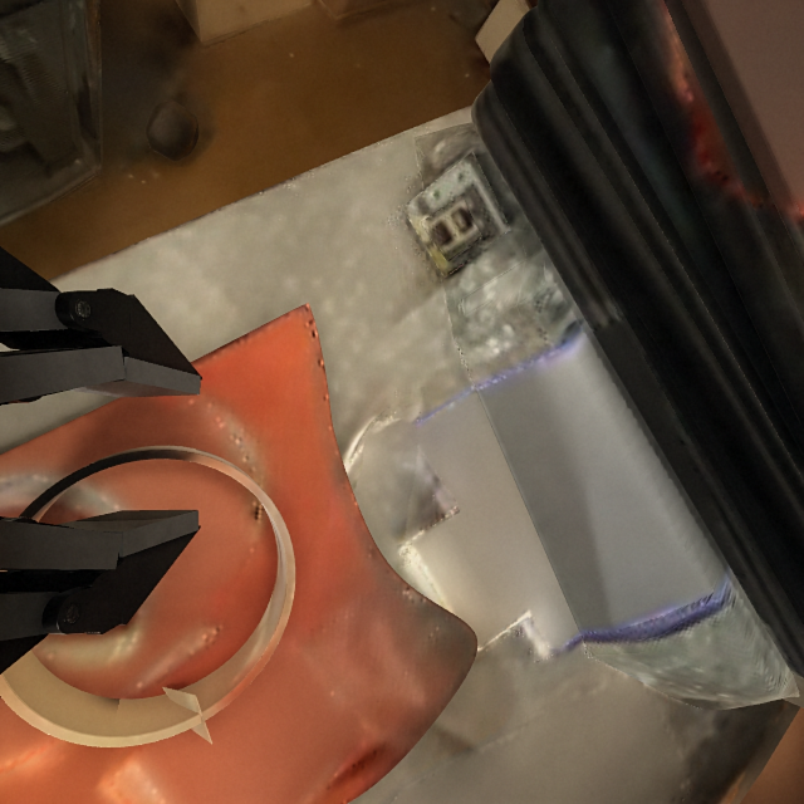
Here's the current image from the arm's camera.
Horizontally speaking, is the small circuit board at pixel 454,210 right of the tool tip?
yes
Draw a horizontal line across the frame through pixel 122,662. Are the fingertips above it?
yes
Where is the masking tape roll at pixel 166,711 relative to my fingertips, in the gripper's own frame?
1.2 centimeters left, 9.6 centimeters down, 3.1 centimeters forward
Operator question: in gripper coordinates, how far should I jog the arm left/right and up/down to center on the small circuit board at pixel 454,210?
9.6 centimeters right, 11.7 centimeters up
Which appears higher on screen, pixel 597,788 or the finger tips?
the finger tips
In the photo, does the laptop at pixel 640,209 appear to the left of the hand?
no
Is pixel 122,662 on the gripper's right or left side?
left
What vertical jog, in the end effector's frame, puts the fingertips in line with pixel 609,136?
11.1 centimeters up
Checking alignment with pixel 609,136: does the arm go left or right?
right
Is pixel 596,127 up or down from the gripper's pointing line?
up
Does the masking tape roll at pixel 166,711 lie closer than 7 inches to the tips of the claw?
yes
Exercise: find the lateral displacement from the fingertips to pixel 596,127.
14.7 centimeters right
